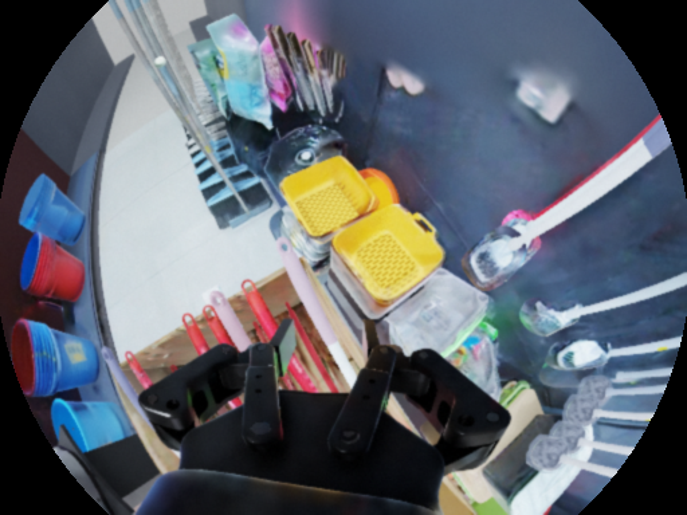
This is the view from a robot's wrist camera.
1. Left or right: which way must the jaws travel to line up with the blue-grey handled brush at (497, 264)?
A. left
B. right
B.
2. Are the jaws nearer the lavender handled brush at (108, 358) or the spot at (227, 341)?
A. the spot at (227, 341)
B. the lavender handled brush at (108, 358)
A.
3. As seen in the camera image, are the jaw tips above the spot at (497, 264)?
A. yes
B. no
B.
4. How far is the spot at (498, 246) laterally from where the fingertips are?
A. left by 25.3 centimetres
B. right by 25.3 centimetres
B.
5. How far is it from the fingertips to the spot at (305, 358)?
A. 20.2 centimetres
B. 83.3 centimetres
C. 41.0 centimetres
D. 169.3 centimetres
C.
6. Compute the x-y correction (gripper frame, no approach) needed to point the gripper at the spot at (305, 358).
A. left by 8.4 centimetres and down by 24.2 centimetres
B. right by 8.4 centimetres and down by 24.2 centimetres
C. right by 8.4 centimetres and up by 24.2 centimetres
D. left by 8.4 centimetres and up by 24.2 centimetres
A.
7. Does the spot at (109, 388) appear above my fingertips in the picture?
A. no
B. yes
A.
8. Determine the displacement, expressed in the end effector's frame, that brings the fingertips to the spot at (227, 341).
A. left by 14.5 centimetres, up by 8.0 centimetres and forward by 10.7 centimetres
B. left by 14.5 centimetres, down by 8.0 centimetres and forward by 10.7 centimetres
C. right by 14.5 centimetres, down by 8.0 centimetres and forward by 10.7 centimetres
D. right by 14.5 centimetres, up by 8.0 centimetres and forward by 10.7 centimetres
B.
